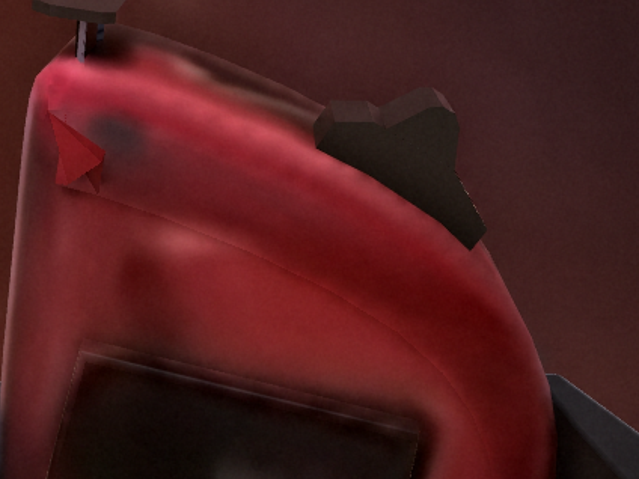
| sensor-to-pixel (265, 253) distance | 8.7 centimeters. |
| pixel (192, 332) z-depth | 8.9 centimeters. |
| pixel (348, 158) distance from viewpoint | 9.5 centimeters. |
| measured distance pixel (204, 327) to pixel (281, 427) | 1.1 centimeters. |
